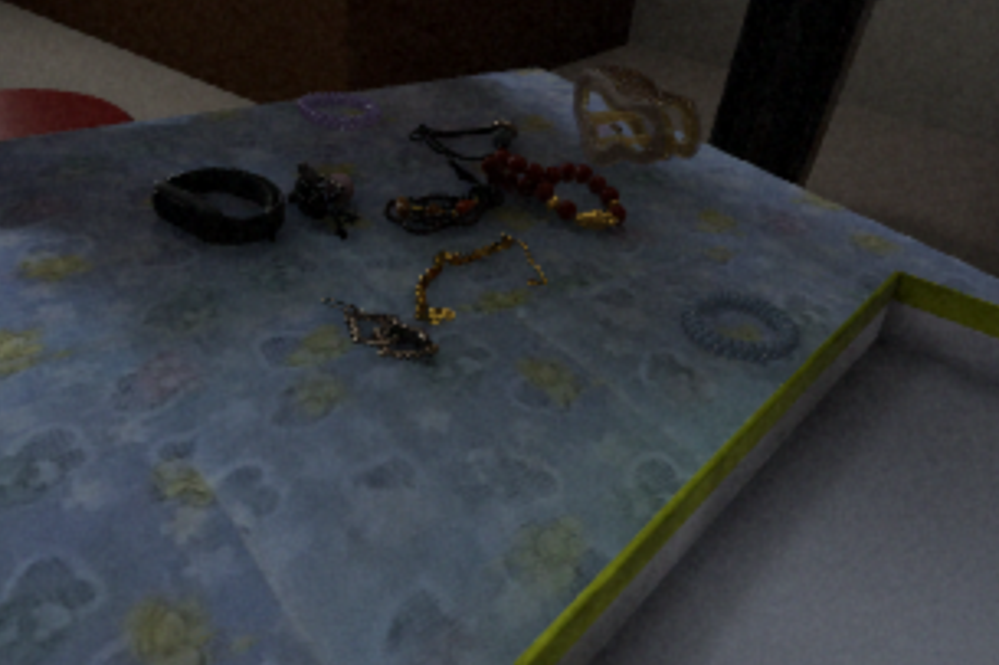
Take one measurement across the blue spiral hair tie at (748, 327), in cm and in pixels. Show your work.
True span ≈ 5.2 cm
Opposite edges: (678, 316), (799, 336)
Apparent span = √((799 − 678)² + (336 − 316)²) = 123 px
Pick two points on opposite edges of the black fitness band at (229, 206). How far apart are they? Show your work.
True span ≈ 6.4 cm
Opposite edges: (153, 206), (284, 206)
Apparent span = 284 − 153 = 131 px
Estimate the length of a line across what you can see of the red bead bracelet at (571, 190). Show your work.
True span ≈ 7.8 cm
Opposite edges: (494, 154), (625, 216)
Apparent span = √((625 − 494)² + (216 − 154)²) = 145 px
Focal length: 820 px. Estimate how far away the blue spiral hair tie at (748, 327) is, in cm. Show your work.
Depth = focal length × true span / apparent span = 820 × 5.2 / 123 = 34.7 cm
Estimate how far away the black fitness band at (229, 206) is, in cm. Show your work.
Depth = focal length × true span / apparent span = 820 × 6.4 / 131 = 40.1 cm
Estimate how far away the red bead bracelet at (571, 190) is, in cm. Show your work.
Depth = focal length × true span / apparent span = 820 × 7.8 / 145 = 44.1 cm
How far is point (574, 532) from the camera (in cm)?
26.9
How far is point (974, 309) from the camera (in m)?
0.347
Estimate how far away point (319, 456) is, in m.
0.285
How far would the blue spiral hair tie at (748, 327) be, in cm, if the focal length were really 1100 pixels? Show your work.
Depth = focal length × true span / apparent span = 1100 × 5.2 / 123 = 46.5 cm
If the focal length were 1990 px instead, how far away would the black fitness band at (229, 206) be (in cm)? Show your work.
Depth = focal length × true span / apparent span = 1990 × 6.4 / 131 = 97.2 cm
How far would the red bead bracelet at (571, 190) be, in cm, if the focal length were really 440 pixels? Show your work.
Depth = focal length × true span / apparent span = 440 × 7.8 / 145 = 23.7 cm
